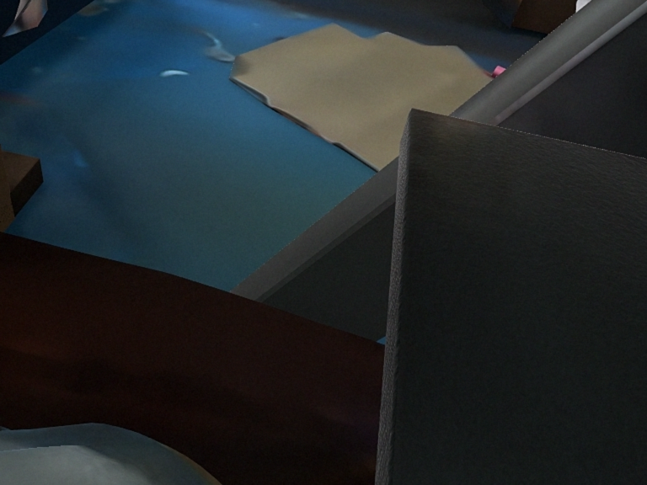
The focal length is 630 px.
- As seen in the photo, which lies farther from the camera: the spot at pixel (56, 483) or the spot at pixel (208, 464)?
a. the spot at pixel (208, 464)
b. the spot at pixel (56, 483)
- a
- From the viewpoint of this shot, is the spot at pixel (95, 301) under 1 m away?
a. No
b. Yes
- b
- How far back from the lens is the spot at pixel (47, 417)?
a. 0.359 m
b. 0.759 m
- a
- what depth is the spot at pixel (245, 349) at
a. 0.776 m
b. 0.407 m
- b
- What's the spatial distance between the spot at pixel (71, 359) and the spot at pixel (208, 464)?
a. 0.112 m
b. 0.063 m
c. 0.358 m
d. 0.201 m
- a
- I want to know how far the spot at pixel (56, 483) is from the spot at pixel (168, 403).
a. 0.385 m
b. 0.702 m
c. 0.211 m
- c
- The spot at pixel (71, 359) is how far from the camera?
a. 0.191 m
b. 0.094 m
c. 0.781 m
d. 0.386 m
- d
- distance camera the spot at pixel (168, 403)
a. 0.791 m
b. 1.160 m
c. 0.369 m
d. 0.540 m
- c
